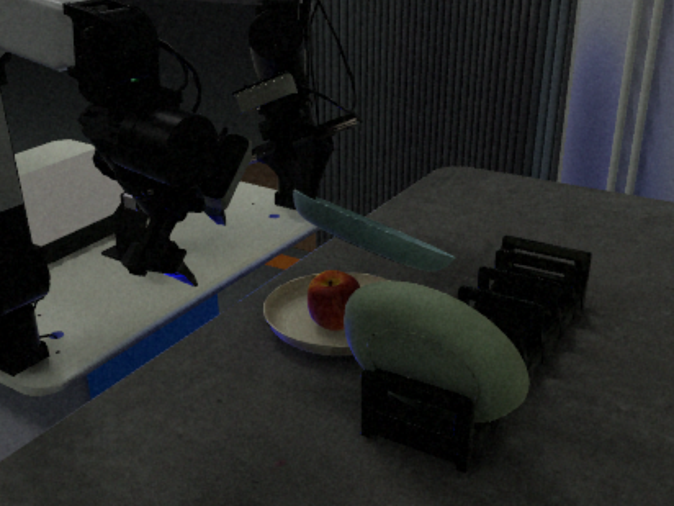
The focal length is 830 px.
- what depth is the blue plate at pixel column 417, row 249 at
Reply in plain English.
- 85 cm or so.
- If I'm looking through this camera, how far away is the black plate rack at pixel column 534, row 298? Reply in plain English.
- 111 cm.
- In this photo, does the green plate at pixel column 473, row 359 lie less than 30 cm from the point the shot was taken from? (Y/N)
- N
